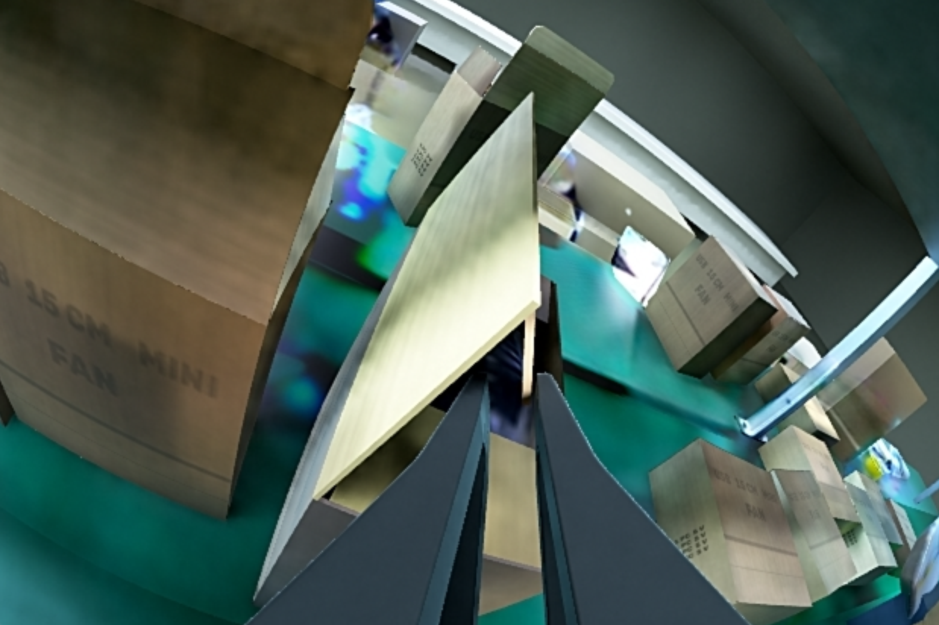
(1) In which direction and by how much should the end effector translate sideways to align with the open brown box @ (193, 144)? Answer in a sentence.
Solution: The lateral move that lines the hand up with the open brown box @ (193, 144) is 8.5 centimeters left.
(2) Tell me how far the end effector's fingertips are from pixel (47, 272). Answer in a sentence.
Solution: The gap from the gripper tips to pixel (47, 272) is around 20.0 centimeters.
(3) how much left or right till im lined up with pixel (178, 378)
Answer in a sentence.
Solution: The arm's lateral step to align the jaws with pixel (178, 378) is 15.0 centimeters left.
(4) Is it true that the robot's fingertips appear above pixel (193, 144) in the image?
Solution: No.
